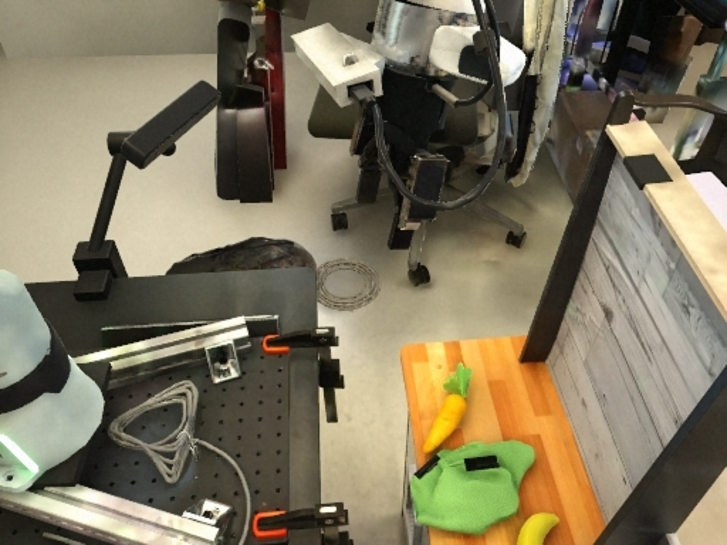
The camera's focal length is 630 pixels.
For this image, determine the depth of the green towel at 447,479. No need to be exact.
0.9 m.
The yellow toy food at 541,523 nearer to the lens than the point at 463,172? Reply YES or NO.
YES.
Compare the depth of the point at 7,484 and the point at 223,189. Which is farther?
The point at 223,189.
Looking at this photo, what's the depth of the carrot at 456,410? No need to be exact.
1.0 m.
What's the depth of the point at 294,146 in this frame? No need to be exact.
2.6 m.
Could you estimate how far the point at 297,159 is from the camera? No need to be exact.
2.5 m.
